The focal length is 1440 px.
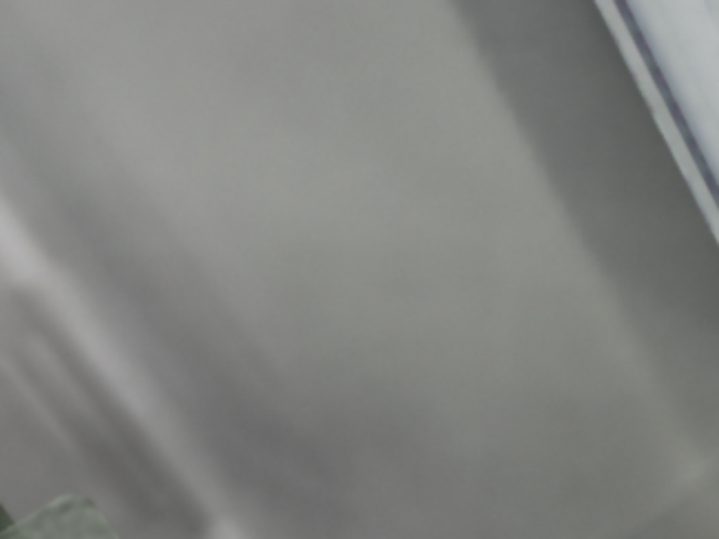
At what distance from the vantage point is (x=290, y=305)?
0.666 feet

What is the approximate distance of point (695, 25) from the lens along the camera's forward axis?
128mm

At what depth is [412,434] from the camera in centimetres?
20.9

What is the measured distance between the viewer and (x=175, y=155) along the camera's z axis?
0.643ft

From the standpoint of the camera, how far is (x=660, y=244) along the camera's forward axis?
20.7 cm

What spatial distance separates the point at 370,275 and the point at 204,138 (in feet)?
0.099

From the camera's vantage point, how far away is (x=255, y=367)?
20.4 centimetres

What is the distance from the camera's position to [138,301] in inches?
7.88

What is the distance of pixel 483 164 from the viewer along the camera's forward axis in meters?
0.201

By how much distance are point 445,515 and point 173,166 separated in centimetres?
6.6

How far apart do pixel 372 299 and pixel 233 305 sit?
0.020 m

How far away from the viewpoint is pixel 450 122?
0.654ft

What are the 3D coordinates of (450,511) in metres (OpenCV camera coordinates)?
(0.013, 0.036, 0.213)

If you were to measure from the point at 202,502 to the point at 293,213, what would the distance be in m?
0.045

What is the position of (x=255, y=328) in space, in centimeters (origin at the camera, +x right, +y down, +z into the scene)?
(-1.5, 0.8, 20.3)

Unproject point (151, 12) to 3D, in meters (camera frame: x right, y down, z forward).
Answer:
(-0.028, -0.034, 0.191)

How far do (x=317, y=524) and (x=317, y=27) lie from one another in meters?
0.072
